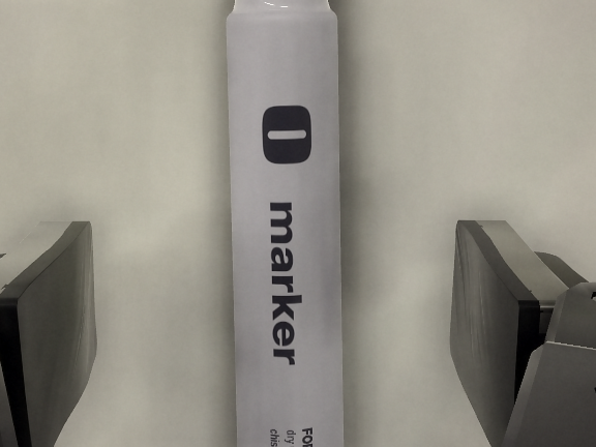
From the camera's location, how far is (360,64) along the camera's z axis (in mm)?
134

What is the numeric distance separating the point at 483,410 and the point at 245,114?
5.1cm

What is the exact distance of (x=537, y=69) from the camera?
135mm

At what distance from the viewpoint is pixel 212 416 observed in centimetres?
14.8

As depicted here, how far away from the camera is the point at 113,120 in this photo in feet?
0.444

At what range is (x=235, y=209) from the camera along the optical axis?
12.7cm

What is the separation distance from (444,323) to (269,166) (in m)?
0.045

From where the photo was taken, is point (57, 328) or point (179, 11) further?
point (179, 11)

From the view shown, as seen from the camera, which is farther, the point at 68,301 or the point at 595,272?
the point at 595,272

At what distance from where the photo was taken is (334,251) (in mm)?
128

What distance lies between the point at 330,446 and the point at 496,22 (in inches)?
2.79

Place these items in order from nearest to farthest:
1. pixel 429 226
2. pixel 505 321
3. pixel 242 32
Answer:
pixel 505 321 < pixel 242 32 < pixel 429 226

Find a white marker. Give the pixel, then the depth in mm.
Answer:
(263,167), 121 mm

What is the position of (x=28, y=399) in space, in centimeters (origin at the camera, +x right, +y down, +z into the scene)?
(-3.0, 2.0, 9.4)

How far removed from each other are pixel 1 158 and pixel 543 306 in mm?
89

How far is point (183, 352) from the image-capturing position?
0.477 ft

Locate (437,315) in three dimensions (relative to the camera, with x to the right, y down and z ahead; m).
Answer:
(0.023, 0.015, 0.144)

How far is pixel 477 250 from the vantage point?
112 mm
